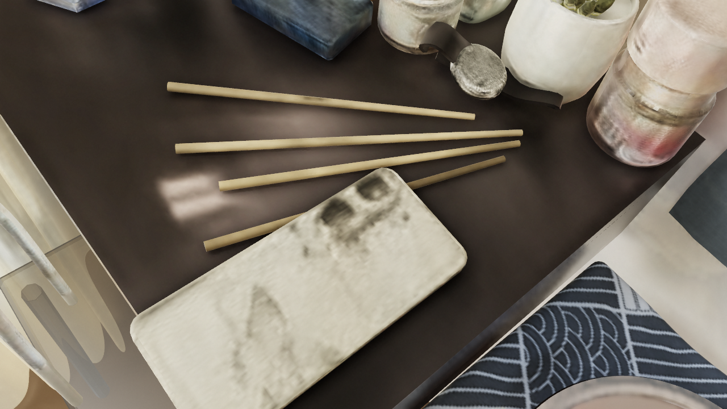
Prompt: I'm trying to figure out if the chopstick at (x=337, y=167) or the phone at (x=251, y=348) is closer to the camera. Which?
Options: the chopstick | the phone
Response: the phone

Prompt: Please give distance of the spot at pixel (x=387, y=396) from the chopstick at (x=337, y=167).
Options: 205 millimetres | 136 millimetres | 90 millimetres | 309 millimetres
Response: 136 millimetres

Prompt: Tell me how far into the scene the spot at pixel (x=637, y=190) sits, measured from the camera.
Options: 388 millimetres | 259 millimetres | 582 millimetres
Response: 388 millimetres

